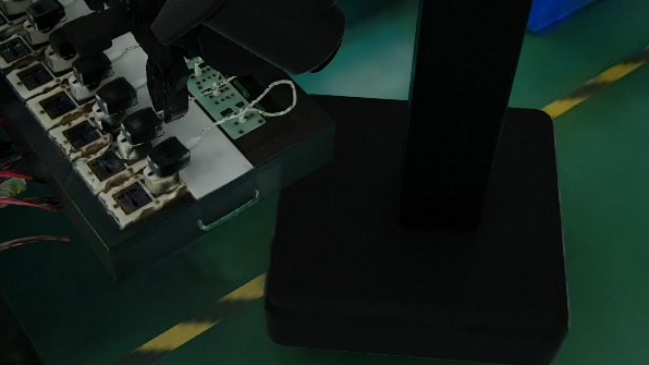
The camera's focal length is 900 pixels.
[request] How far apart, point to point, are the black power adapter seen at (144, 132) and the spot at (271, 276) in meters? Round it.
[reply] 0.6 metres
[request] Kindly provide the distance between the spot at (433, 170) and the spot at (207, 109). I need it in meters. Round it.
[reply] 0.5 metres
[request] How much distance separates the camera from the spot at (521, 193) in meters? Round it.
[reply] 1.9 metres
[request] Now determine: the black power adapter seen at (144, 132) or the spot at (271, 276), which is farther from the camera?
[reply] the spot at (271, 276)
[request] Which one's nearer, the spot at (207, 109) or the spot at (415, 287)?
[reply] the spot at (207, 109)
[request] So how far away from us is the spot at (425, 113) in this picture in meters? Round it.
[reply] 1.6 metres
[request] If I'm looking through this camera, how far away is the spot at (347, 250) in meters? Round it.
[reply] 1.8 metres
